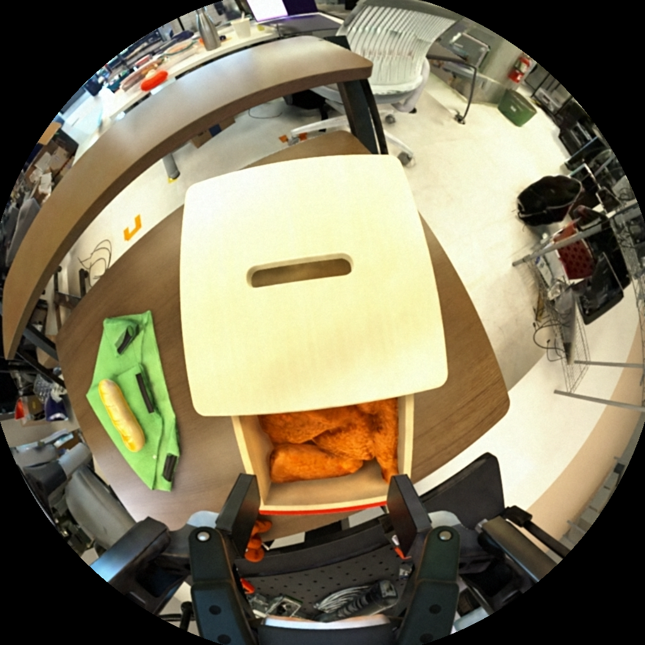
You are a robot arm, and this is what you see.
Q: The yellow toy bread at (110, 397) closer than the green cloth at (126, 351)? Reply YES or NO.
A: YES
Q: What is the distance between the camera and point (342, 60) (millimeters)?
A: Around 118 millimeters.
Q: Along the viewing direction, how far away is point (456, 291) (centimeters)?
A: Approximately 23.0 centimeters.
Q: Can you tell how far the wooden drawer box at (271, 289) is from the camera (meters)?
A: The wooden drawer box at (271, 289) sits about 0.118 meters away.
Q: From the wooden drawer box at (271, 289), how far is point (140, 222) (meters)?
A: That's roughly 1.450 meters.
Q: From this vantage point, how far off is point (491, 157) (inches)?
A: That's 39.5 inches.
